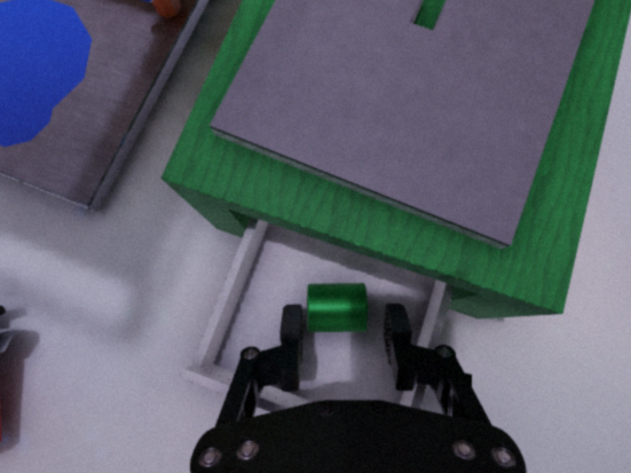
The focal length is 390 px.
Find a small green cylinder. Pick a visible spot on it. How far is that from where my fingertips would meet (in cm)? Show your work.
Where the fingertips would meet: pixel (344, 327), depth ~ 17.0 cm
Small green cylinder: pixel (340, 308), depth ~ 17.2 cm
Forward = object depth - fingertip depth = 17.2 - 17.0 = 0.2 cm
Right of the fingertips ~ -0.1 cm
Down from the fingertips ~ -0.7 cm
Distance = sqrt(forward**2 + right**2 + down**2) = sqrt(0.2**2 + (-0.1)**2 + (-0.7)**2) = 0.7 cm
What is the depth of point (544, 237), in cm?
13.4
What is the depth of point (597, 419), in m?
0.191
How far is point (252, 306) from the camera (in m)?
0.195
